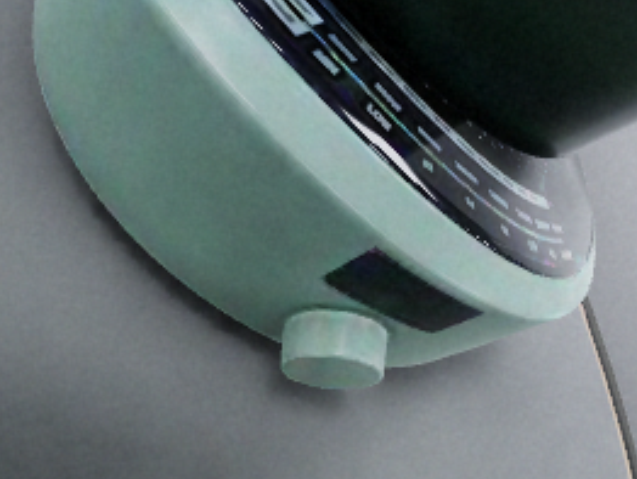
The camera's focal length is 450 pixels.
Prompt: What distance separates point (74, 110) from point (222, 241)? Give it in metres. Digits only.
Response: 0.049

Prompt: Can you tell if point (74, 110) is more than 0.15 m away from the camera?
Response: no

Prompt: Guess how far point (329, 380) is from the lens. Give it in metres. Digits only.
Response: 0.109

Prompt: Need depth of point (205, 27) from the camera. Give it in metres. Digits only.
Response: 0.069

